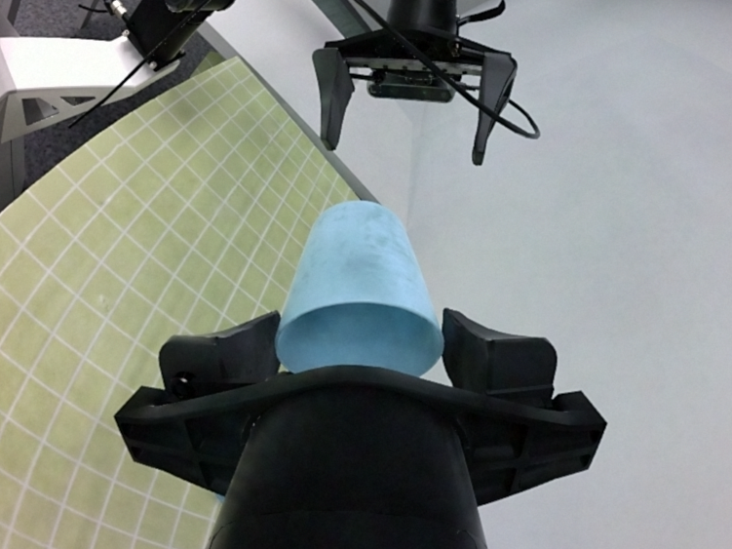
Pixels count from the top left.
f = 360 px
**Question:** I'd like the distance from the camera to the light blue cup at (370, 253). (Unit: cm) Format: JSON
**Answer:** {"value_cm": 15.6}

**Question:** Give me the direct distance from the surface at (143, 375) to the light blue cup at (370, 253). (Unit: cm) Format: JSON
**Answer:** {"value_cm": 30.7}

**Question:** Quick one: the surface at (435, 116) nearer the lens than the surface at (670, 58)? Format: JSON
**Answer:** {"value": false}

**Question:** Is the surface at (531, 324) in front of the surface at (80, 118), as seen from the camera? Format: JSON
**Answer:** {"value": false}

